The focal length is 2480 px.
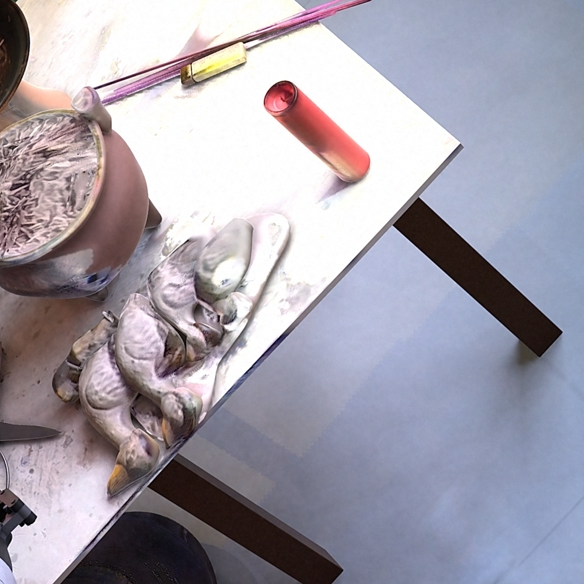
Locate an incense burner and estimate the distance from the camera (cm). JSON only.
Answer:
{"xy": [66, 184], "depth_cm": 238.2}

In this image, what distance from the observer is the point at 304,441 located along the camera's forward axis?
9.650 feet

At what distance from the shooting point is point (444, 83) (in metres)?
3.045

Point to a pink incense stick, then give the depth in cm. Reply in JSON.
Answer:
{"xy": [347, 6], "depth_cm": 249.6}

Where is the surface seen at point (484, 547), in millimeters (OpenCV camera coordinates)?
(214, 285, 2764)

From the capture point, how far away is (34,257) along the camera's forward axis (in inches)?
93.34

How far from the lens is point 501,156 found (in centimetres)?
296.0

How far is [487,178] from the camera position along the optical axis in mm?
2957

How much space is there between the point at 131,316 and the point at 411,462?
22.10 inches

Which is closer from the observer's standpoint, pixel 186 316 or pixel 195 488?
pixel 186 316

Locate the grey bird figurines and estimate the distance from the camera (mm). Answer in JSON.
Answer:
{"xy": [197, 279], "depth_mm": 2401}

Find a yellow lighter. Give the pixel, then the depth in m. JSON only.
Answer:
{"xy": [238, 52], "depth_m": 2.538}

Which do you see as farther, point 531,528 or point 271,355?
point 271,355

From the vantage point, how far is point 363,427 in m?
2.907

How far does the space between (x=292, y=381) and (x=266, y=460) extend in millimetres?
102

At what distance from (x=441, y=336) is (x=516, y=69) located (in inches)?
13.72

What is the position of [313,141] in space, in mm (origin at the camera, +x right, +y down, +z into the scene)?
(20, -142, 2339)

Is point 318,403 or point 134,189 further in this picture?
point 318,403

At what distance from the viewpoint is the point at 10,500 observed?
7.149ft

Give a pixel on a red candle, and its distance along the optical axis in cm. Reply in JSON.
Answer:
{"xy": [305, 115], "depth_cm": 231.1}

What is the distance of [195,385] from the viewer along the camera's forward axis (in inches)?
93.91

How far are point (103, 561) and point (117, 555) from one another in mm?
20
